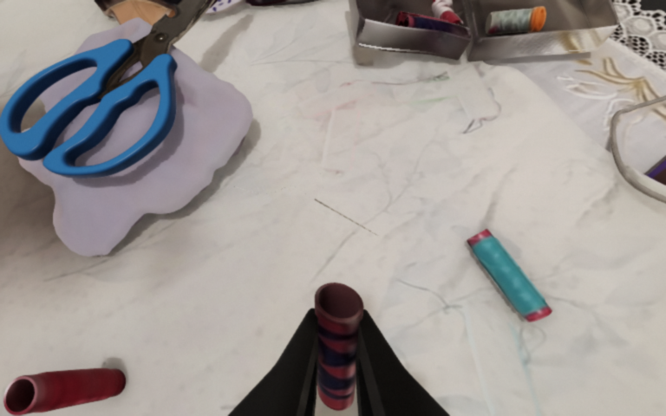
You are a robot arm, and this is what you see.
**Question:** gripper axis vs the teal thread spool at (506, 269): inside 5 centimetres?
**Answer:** No

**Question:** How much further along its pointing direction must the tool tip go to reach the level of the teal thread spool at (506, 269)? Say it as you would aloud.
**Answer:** Seven centimetres

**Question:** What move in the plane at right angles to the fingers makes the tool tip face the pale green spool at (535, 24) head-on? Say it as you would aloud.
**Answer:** Seventeen centimetres to the right; eleven centimetres up

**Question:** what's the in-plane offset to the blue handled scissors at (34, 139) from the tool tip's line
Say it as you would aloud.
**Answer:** Eighteen centimetres to the left; four centimetres up

